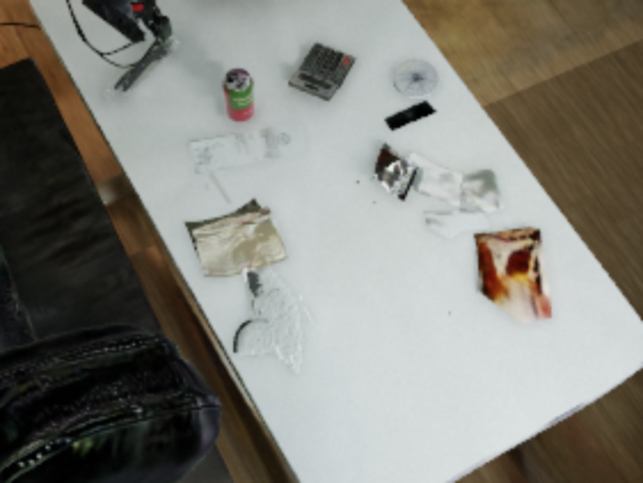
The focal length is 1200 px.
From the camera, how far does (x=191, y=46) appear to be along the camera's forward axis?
2705 millimetres

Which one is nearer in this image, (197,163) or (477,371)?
(477,371)

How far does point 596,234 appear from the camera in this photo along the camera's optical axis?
3324mm

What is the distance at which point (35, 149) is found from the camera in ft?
9.263

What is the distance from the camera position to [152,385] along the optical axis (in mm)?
2316

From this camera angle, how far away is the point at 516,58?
3602 millimetres

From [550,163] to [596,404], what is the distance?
2.389 feet

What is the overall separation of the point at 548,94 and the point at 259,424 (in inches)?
51.75

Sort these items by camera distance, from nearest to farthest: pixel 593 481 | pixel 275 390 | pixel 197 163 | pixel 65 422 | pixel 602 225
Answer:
pixel 65 422
pixel 275 390
pixel 197 163
pixel 593 481
pixel 602 225

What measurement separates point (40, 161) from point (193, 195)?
1.600 feet

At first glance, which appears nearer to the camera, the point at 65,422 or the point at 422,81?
the point at 65,422

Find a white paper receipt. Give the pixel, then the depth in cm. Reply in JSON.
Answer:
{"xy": [271, 138], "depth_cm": 259.1}

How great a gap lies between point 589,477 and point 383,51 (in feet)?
3.903

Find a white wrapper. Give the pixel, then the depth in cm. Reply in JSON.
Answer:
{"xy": [481, 179], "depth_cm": 254.0}

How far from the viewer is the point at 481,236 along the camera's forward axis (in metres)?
2.477

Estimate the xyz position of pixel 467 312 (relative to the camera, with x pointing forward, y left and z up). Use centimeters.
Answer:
(240.6, -29.4, -14.2)

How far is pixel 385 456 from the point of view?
7.438ft

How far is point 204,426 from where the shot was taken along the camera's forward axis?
234.7cm

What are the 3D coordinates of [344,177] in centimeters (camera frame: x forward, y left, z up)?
(255.0, -4.9, 13.6)
